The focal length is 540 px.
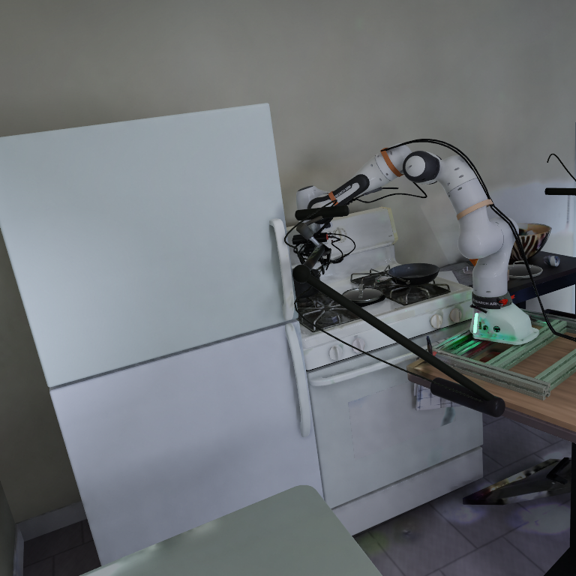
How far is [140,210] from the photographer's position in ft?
4.79

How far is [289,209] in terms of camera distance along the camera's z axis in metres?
2.57

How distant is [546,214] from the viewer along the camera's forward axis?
3.22 metres

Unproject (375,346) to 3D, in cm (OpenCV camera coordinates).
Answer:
(31.8, 21.4, 195.8)

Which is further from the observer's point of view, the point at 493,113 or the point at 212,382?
the point at 493,113

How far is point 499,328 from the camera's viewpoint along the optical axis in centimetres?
179.9

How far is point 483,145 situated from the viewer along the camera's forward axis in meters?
2.93

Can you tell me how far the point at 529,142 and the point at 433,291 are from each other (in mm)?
1412

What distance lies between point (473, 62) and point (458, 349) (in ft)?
5.70

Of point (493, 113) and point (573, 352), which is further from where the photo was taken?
point (493, 113)

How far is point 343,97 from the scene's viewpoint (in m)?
2.55

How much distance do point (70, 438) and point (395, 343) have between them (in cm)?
114.8

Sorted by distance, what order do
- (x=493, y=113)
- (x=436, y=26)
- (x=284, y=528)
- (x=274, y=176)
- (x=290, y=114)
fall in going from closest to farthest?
(x=284, y=528), (x=274, y=176), (x=290, y=114), (x=436, y=26), (x=493, y=113)

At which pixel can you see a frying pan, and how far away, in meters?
[399, 273], 2.289 meters

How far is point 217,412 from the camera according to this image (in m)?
1.69

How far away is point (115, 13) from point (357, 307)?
1551 millimetres

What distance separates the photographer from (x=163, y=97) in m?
2.24

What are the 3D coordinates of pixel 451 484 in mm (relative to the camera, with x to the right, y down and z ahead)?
(695, 832, 2282)
